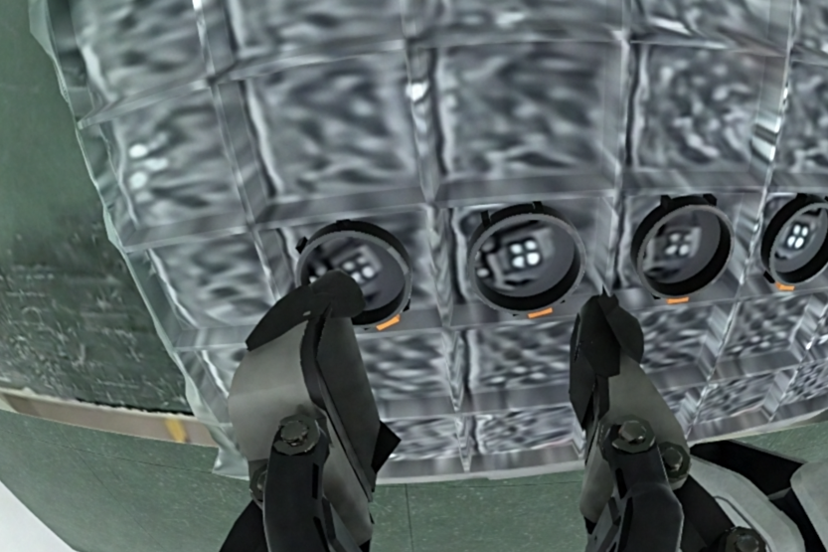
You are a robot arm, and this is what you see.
is the gripper right of the spot at pixel [105, 65]
A) Yes
B) No
A) Yes
Does the end effector have to travel left to line up with the watch housing at pixel [659, 259]?
A) Yes
B) No
B) No
how much further does the gripper need to advance to be level with the watch housing at pixel [659, 259]
A) 5.8 cm
B) 2.9 cm
A) 5.8 cm
The spot at pixel [722, 215], left or right of the fingertips, and how much?
A) 10.4 cm to the right
B) 10.4 cm to the left
A) 10.4 cm to the right
The spot at pixel [722, 215] — how far ahead of the fingertips along the approach axis?
A) 5.1 cm
B) 9.4 cm
C) 17.4 cm
A) 5.1 cm
